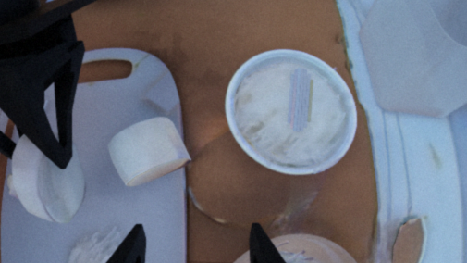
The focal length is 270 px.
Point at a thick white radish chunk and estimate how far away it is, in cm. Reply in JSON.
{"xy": [32, 169], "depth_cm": 13.6}
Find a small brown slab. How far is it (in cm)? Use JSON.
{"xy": [411, 256], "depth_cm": 20.4}
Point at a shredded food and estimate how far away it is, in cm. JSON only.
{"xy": [317, 142], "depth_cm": 20.3}
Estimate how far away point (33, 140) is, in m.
0.128
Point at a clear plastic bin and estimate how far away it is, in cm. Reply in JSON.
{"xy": [449, 45], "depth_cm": 13.7}
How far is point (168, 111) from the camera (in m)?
0.261
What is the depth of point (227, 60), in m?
0.283
